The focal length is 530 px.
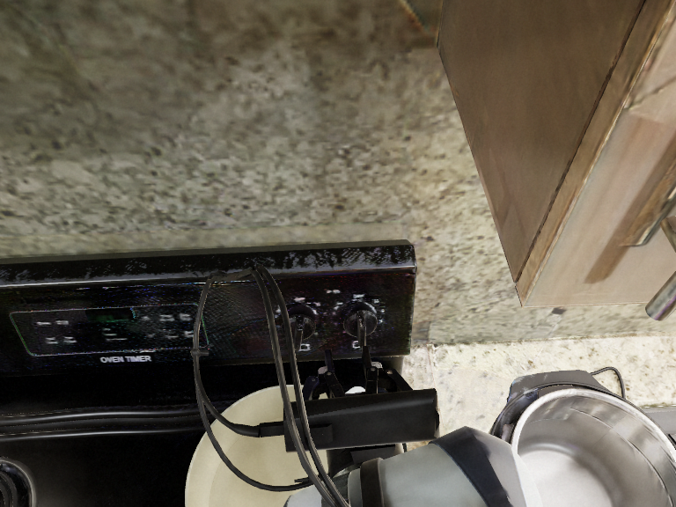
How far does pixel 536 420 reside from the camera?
0.723 metres

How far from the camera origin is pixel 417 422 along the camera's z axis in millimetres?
442

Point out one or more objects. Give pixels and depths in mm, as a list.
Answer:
- burner knob [360,325]: 636 mm

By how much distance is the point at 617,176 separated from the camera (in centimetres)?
22.9

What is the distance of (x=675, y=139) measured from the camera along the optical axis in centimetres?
21.4

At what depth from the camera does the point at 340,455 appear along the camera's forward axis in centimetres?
48.7

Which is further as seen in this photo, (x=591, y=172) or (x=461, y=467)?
(x=461, y=467)

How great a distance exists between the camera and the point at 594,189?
235 mm

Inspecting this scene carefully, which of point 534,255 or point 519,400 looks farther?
point 519,400

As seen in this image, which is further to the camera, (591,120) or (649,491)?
(649,491)

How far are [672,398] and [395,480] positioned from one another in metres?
0.770

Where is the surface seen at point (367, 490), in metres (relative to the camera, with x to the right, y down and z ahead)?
(0.018, 0.149, 0.330)

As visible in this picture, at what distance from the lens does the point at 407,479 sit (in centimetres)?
33.0

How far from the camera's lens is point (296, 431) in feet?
1.078

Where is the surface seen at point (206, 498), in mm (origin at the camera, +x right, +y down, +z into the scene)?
(-174, 324, 696)

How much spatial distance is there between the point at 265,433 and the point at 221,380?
1.299 ft

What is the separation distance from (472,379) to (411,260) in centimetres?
37.2

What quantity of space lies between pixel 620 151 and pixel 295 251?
0.465m
